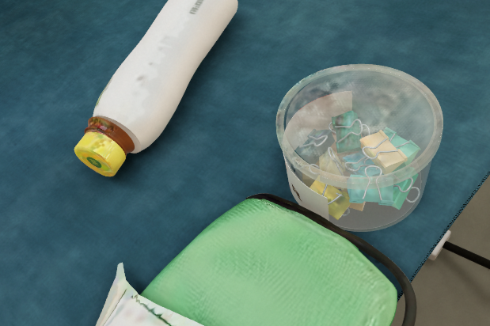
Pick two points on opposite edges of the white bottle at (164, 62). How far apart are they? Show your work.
Real size ≈ 5.7 cm
Endpoints: (136, 45), (190, 79)
Size in pixels = √((190 - 136)² + (79 - 45)²) = 64 px
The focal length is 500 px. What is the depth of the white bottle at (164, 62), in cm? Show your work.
Depth = focal length × real size / size in pixels = 500 × 5.7 / 64 = 44.5 cm
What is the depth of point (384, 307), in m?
0.308
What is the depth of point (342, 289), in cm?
31.8
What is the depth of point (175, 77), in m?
0.438
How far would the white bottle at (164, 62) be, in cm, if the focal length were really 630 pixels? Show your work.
Depth = focal length × real size / size in pixels = 630 × 5.7 / 64 = 56.1 cm
